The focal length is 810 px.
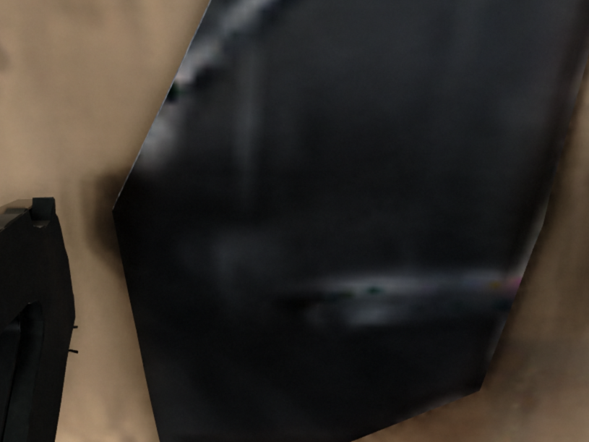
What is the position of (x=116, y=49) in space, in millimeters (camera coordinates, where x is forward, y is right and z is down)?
(88, -19, -19)

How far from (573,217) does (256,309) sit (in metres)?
0.04

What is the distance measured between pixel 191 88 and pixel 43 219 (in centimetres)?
2.1

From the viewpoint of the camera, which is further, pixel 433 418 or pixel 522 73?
pixel 433 418

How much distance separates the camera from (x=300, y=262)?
0.10 meters

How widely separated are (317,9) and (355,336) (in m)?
0.04

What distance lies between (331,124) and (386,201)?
0.01 metres

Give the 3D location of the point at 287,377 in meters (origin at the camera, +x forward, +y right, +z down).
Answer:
(0.111, -0.001, 0.021)

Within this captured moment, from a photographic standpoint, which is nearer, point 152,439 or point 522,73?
point 522,73

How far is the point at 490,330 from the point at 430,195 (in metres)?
0.02

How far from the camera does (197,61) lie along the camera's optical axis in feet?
0.28

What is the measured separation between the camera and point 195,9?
8.5 centimetres

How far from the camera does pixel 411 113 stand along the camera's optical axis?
3.47 inches

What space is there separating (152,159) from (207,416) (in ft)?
0.13

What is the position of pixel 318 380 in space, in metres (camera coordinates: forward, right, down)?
(0.111, 0.003, 0.022)

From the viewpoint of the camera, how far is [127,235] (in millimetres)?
98

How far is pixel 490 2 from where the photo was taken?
0.08 metres

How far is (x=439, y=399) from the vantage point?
0.11 meters

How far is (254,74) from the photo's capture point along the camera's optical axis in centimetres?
8.6

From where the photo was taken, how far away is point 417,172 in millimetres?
92

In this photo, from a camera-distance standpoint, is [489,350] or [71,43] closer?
[71,43]
